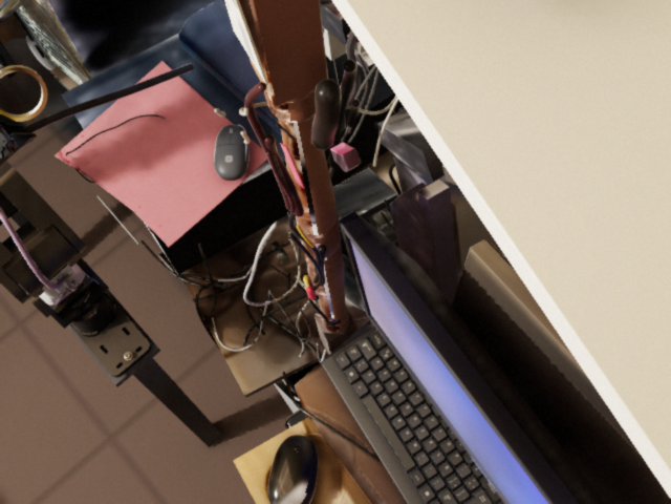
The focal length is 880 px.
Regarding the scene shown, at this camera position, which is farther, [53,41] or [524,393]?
[53,41]

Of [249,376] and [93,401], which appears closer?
[249,376]

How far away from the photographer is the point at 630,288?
44.5cm

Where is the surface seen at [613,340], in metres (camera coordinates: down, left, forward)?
(0.044, -0.138, 0.435)

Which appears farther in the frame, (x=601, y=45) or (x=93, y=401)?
(x=93, y=401)

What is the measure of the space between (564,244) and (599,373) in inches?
2.71

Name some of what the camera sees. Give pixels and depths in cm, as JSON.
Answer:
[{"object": "screen", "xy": [505, 462], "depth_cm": 96.1}, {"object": "pink mouse mat", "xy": [176, 181], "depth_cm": 138.3}, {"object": "black mouse", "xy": [299, 454], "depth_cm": 123.3}, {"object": "long dark bar", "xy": [31, 127], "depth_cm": 127.4}]

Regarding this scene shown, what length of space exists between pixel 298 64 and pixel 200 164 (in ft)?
2.383

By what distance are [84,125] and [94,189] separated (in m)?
1.011

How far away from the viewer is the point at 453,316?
3.124 feet

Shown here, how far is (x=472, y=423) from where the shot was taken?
1012 millimetres

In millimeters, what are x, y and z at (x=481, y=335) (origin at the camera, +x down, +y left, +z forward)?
(101, -177, 1063)

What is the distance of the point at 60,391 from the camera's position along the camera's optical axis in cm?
219.9

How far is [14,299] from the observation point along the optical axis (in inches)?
90.66

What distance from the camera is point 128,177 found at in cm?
139.0

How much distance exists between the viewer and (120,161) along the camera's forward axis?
1.403m

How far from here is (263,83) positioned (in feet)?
2.279

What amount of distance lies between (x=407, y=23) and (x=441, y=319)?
454mm
